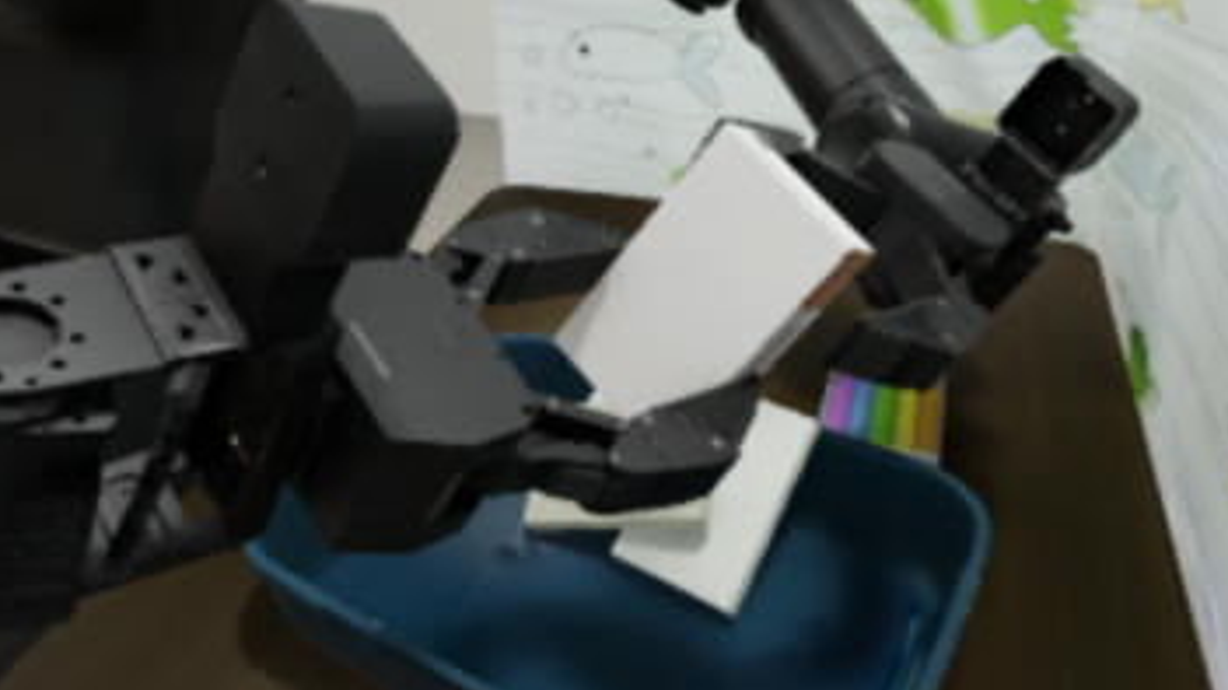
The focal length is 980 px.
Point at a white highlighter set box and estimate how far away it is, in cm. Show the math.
Pixel: (725, 302)
Endpoints: (604, 398), (806, 182)
Size in pixels = √((806 - 604)² + (398 - 182)²) = 296 px
Real size ≈ 12.5 cm
Depth = focal length · real size / size in pixels = 980 · 12.5 / 296 = 41.4 cm
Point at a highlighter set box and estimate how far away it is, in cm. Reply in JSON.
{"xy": [711, 558], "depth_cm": 53.8}
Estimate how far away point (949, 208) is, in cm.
48.6
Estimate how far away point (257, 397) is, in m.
0.292
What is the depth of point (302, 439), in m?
0.283
